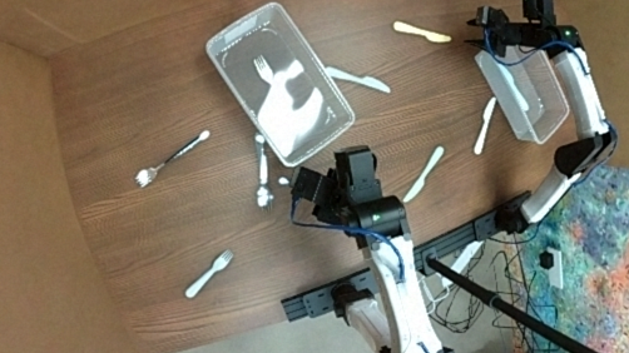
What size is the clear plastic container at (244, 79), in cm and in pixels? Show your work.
Actual size ≈ 32.2 cm
Edges: (238, 20), (323, 146)
Size in pixels = √((323 - 238)² + (146 - 20)²) = 152 px
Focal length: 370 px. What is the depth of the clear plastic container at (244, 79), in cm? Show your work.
Depth = focal length · actual size / size in pixels = 370 · 32.2 / 152 = 78.4 cm
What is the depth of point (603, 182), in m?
1.149
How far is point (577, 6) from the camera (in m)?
1.045
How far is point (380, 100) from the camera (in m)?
0.900
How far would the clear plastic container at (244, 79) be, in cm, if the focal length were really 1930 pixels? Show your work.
Depth = focal length · actual size / size in pixels = 1930 · 32.2 / 152 = 408.9 cm
